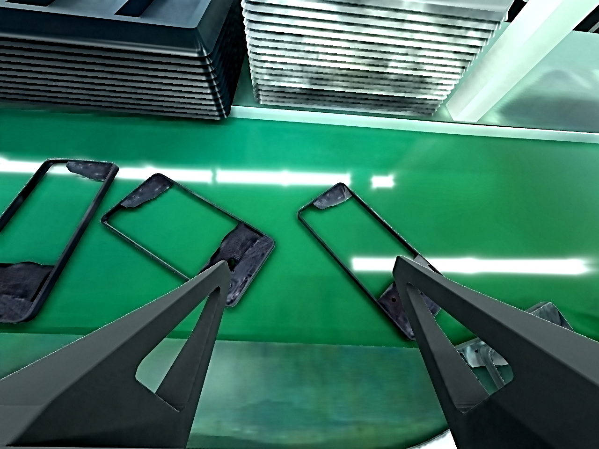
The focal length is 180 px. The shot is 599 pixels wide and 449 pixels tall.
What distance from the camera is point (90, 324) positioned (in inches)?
6.17

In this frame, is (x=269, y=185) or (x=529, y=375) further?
(x=269, y=185)

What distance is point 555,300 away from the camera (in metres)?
0.20

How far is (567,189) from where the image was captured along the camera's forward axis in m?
0.27

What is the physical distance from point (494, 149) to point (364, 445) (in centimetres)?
42.4

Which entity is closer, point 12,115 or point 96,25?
point 96,25

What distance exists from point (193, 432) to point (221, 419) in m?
0.02

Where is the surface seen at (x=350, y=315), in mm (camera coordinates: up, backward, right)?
(-88, -176, 49)

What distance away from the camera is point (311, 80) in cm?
24.8

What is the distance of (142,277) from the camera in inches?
6.90

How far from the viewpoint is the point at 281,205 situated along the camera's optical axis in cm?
22.1

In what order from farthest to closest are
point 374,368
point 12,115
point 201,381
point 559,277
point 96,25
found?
point 12,115
point 559,277
point 96,25
point 374,368
point 201,381

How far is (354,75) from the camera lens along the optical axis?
0.24 metres

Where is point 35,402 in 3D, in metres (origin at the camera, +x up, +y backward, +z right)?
(-0.035, -0.035, -0.051)

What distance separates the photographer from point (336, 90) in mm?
258

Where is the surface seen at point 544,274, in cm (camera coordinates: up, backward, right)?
(-5.8, -21.1, 28.5)

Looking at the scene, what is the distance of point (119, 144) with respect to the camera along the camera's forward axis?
238 mm

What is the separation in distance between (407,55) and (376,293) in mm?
288

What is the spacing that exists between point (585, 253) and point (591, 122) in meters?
0.30

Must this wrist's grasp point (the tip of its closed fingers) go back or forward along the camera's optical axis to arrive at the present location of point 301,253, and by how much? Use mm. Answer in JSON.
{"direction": "forward", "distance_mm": 89}

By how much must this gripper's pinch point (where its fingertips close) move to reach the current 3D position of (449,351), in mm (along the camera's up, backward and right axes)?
(-30, 30, 58)

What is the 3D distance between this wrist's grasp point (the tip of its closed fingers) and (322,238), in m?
0.10

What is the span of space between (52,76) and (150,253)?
0.802 feet

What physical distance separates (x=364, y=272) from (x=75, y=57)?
383 mm

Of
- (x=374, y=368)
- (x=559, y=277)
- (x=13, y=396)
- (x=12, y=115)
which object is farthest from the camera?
(x=12, y=115)

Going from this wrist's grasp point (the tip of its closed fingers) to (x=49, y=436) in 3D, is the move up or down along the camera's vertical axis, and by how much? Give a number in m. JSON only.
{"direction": "down", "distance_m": 0.016}
